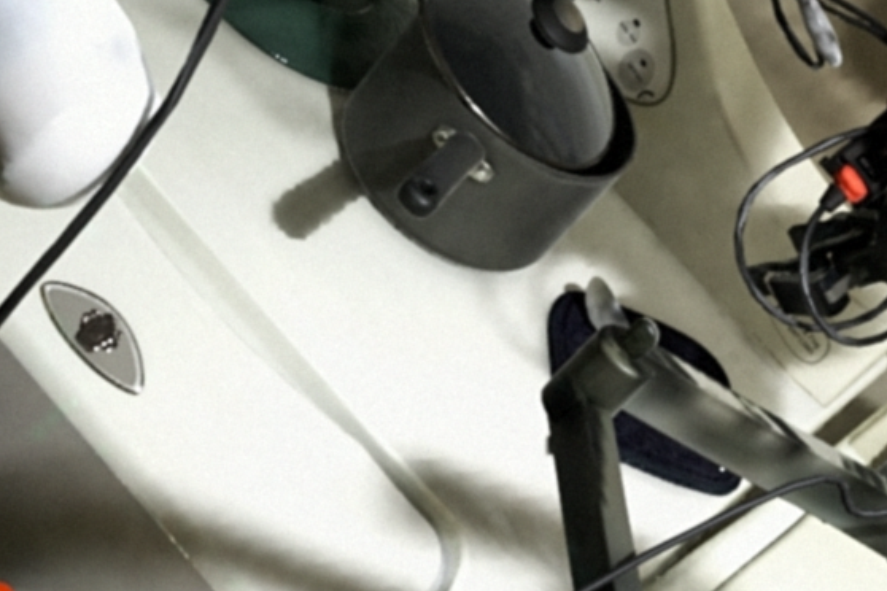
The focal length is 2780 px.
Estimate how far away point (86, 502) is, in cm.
179.1
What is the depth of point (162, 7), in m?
1.99
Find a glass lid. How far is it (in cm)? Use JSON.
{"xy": [552, 61], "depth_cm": 196.7}
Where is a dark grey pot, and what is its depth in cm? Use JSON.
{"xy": [426, 126], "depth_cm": 193.1}
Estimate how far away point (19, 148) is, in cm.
136.0
